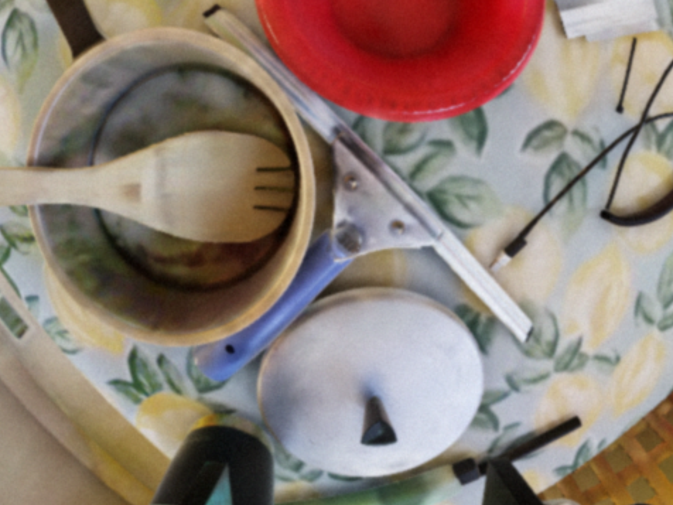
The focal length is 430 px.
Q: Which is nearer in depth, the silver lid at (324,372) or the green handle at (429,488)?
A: silver lid
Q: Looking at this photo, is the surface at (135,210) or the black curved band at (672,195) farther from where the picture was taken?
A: black curved band at (672,195)
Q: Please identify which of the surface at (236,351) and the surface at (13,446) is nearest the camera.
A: surface at (236,351)
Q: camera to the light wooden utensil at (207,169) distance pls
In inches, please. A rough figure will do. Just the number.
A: 9
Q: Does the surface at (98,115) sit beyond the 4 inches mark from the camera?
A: yes
